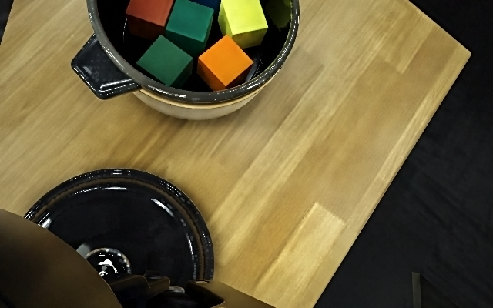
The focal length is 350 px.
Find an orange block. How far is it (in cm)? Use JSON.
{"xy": [216, 71], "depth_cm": 22.3}
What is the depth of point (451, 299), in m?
1.057
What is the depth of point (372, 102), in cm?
27.7
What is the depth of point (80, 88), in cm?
23.6
